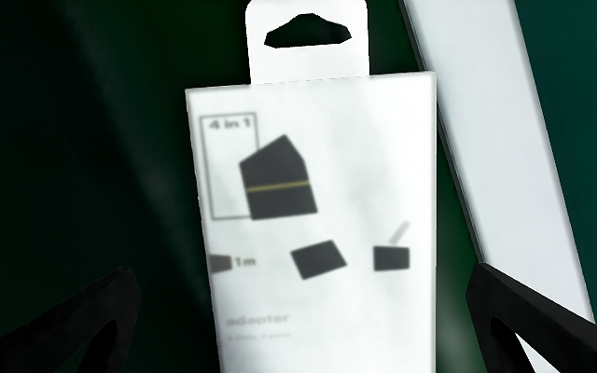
(1) Compute the depth of the white box at (x=309, y=155) in camera coordinates. [centimeters] Return JSON.
Solution: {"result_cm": 14.4}
(2) If you measured straight from the point at (x=501, y=283) to the point at (x=247, y=182) with a ruler, what would you get? [centimeters] Return JSON.
Solution: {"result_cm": 9.2}
(3) Where along the depth axis is the point at (x=247, y=182), counting from the camera? [centimeters] Return JSON.
Solution: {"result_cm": 14.6}
(4) Determine whether the point at (x=501, y=283) is positioned farther from the camera than the point at (x=353, y=241). Return JSON.
Solution: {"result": false}
(5) I need to know which is nearer the camera, the point at (x=367, y=137) or the point at (x=484, y=288). Return JSON.
Solution: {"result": "point at (x=484, y=288)"}
(6) How far does the point at (x=255, y=258) lie from the point of view of this shot? [centimeters] Return JSON.
Solution: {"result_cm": 15.2}
(7) How far would I have to move to get from the white box at (x=309, y=155) to the point at (x=367, y=137) in a straight line? [centimeters] Return JSON.
Solution: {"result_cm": 2.3}
(8) What's the depth of the point at (x=216, y=262) in this frame? [centimeters] Return JSON.
Solution: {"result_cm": 15.2}
